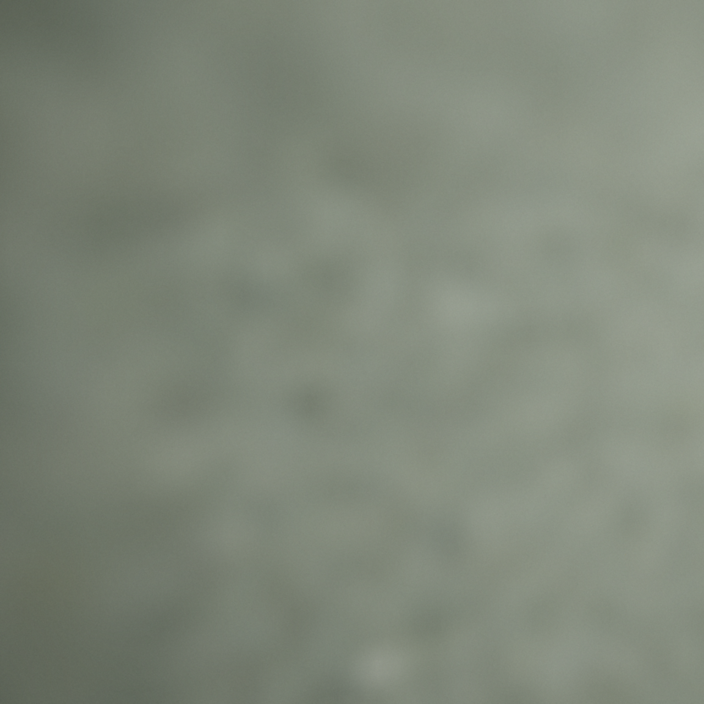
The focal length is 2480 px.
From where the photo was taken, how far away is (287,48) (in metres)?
3.84

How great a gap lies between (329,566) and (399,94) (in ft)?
2.49

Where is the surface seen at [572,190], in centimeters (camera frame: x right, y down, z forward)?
(35.9, -26.3, 403.6)

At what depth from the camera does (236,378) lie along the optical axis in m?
3.87

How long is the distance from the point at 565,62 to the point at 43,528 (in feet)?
3.67

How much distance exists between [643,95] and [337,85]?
0.53 m

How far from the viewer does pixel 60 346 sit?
376.9 cm

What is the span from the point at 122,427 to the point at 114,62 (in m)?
0.56

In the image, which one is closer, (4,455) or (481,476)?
(4,455)

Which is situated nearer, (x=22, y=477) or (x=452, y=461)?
(x=22, y=477)

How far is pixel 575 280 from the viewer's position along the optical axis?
13.310 feet

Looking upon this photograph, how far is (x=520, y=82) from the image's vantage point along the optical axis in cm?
398.0

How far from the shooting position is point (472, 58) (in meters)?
3.95

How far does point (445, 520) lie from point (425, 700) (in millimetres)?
299

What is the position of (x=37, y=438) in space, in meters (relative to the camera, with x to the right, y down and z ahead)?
(-0.478, 0.132, 3.774)

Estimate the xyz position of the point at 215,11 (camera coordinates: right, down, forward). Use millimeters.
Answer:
(-208, -520, 3791)

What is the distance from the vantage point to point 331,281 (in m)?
3.91

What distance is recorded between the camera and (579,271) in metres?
4.06

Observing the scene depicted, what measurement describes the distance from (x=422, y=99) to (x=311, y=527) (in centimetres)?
70.0

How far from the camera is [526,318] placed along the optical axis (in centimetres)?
403.4
